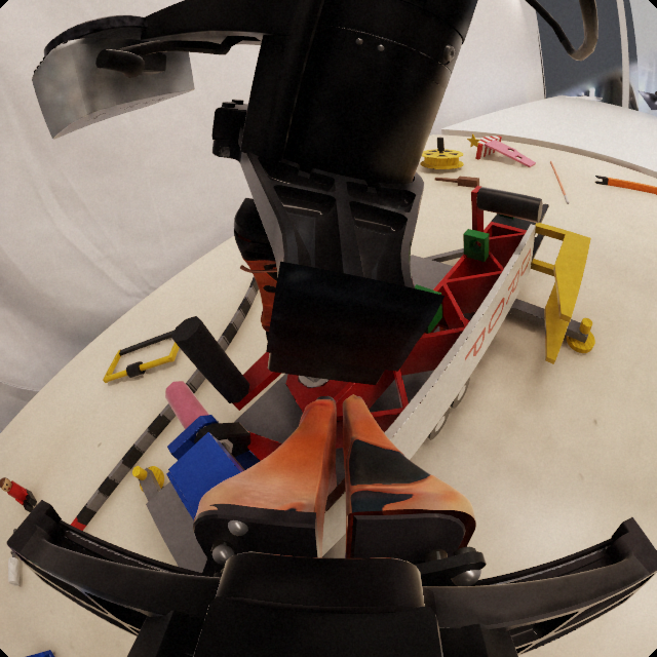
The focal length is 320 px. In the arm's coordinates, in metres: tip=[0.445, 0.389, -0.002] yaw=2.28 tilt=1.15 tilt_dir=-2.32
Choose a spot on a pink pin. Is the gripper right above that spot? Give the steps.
Pink pin: at (185, 404)
Going straight down, the gripper lands at: (365, 467)
Offset right in the image ≈ -0.077 m
Offset up in the image ≈ 0.011 m
Image right, in the arm's axes = (cos(yaw), sin(yaw)) = (cos(2.28), sin(2.28)) = (-0.651, 0.759)
Image up, in the arm's axes = (-sin(yaw), cos(yaw)) = (-0.759, -0.651)
Move = offset right × image right + offset up × image up = -0.077 × (-0.651, 0.759) + 0.011 × (-0.759, -0.651) = (0.042, -0.066) m
New position = tip + move = (0.445, 0.389) + (0.042, -0.066) = (0.487, 0.323) m
Length of the move = √(0.042² + (-0.066)²) = 0.078 m
Lined up (within 0.02 m)? 0.078 ≥ 0.02, so no
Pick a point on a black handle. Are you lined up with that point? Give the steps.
Black handle: at (230, 386)
Going straight down, the gripper lands at: (365, 467)
Offset right in the image ≈ -0.048 m
Offset up in the image ≈ 0.016 m
Image right, in the arm's axes = (cos(yaw), sin(yaw)) = (cos(2.28), sin(2.28)) = (-0.651, 0.759)
Image up, in the arm's axes = (-sin(yaw), cos(yaw)) = (-0.759, -0.651)
Move = offset right × image right + offset up × image up = -0.048 × (-0.651, 0.759) + 0.016 × (-0.759, -0.651) = (0.019, -0.047) m
New position = tip + move = (0.445, 0.389) + (0.019, -0.047) = (0.464, 0.342) m
Length of the move = √(0.019² + (-0.047)²) = 0.051 m
Lined up (within 0.02 m)? 0.051 ≥ 0.02, so no
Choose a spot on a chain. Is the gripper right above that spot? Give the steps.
Chain: at (168, 412)
Going straight down, the gripper lands at: (365, 467)
Offset right in the image ≈ -0.165 m
Offset up in the image ≈ 0.055 m
Image right, in the arm's axes = (cos(yaw), sin(yaw)) = (cos(2.28), sin(2.28)) = (-0.651, 0.759)
Image up, in the arm's axes = (-sin(yaw), cos(yaw)) = (-0.759, -0.651)
Move = offset right × image right + offset up × image up = -0.165 × (-0.651, 0.759) + 0.055 × (-0.759, -0.651) = (0.066, -0.161) m
New position = tip + move = (0.445, 0.389) + (0.066, -0.161) = (0.511, 0.228) m
Length of the move = √(0.066² + (-0.161)²) = 0.174 m
Lined up (within 0.02 m)? 0.174 ≥ 0.02, so no
